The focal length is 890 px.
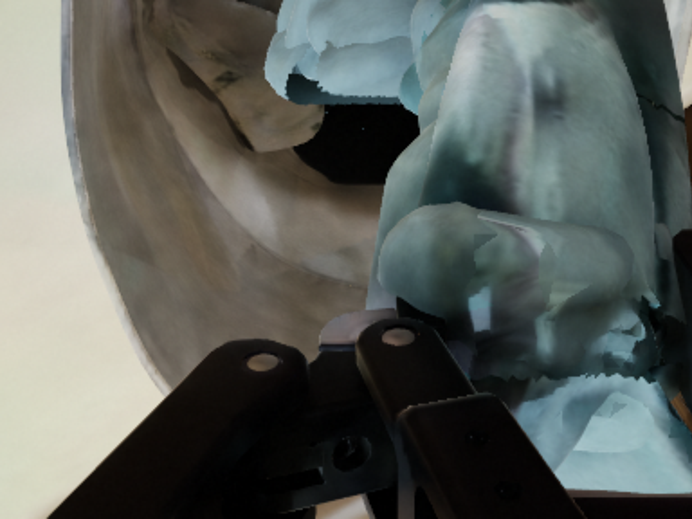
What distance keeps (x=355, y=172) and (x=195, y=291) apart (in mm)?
242

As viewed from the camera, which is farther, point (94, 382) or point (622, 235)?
point (94, 382)

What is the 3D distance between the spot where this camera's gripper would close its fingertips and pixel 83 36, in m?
0.287

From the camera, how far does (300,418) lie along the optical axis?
11.6 cm

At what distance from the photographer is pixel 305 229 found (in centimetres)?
65.9

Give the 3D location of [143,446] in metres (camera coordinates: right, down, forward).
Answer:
(-0.023, 0.021, 0.102)

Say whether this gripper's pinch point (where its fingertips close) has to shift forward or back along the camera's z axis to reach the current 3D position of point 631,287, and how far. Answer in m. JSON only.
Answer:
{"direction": "back", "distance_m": 0.031}

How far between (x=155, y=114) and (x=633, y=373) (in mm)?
483

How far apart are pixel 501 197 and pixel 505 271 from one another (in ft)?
0.043

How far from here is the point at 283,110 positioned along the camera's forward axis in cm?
61.5

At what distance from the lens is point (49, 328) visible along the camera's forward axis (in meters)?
0.865

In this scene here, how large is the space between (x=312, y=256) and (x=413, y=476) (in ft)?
1.742

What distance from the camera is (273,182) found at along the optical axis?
0.693 meters

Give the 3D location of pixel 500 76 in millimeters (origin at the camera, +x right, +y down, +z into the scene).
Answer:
(25, -30, 143)

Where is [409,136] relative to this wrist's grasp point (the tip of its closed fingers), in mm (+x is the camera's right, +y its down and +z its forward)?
(12, -98, 514)

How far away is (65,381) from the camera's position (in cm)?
89.2

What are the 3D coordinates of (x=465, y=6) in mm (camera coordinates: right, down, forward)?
(22, -46, 163)

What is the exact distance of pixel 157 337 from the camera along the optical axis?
421 millimetres

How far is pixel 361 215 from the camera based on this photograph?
0.719 m

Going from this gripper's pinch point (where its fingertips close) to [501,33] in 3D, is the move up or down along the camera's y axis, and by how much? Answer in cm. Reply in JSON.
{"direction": "up", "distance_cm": 4.1}

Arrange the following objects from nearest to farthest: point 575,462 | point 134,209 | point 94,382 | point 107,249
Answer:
point 575,462, point 107,249, point 134,209, point 94,382

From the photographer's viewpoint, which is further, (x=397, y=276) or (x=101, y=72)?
(x=101, y=72)

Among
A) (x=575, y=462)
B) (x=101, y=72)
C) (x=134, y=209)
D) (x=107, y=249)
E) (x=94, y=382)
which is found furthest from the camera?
(x=94, y=382)

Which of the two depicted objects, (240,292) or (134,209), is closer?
(134,209)

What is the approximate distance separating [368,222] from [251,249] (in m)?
0.148

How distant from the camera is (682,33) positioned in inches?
14.36

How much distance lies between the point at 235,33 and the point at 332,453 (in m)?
0.475
